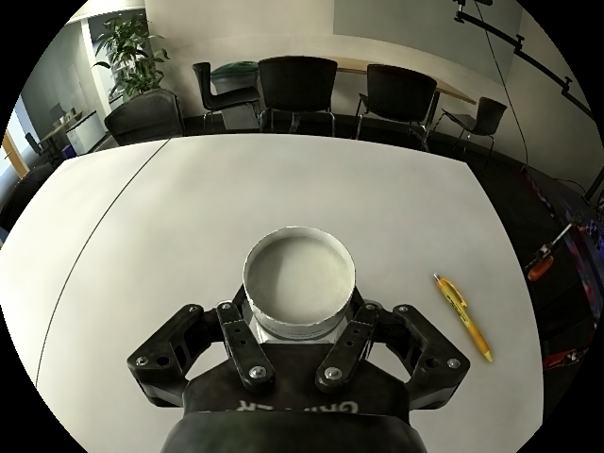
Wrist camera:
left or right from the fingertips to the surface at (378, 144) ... right
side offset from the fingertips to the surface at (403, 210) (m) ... 0.153 to the right
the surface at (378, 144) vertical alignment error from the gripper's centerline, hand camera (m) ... 0.180 up
